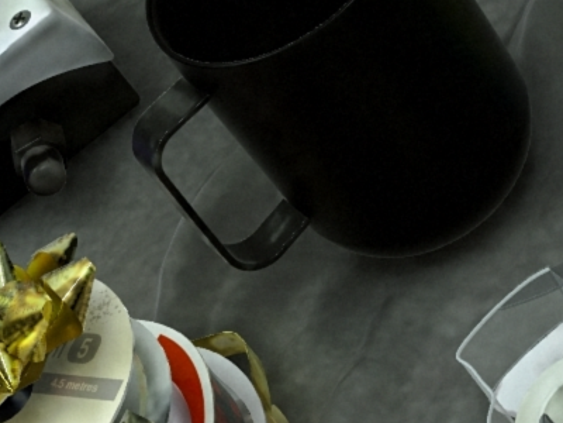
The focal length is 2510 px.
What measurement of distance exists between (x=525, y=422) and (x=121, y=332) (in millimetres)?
111

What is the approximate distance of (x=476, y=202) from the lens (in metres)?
0.74

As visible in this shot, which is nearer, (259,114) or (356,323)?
(259,114)

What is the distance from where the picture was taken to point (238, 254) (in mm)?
750

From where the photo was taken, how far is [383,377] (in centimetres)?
73.5

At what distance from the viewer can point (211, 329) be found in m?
0.78

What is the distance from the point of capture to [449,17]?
711mm

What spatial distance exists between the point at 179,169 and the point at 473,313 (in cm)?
14.3

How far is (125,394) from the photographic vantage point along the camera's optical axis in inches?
25.99

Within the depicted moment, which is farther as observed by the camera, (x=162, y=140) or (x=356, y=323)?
(x=356, y=323)

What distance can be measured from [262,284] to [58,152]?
0.10 metres

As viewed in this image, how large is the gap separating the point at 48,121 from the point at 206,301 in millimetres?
101

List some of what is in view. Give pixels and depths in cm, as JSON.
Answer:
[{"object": "emergency stop box", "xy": [6, 75], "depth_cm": 83.7}, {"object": "small white tape roll", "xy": [548, 418], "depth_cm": 67.2}]

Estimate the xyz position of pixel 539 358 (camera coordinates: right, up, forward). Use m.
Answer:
(0.073, -0.042, 0.712)

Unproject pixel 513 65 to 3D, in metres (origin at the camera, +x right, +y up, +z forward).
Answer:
(0.069, 0.043, 0.749)

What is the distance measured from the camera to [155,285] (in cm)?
81.0

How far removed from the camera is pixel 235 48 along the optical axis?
75.8 cm
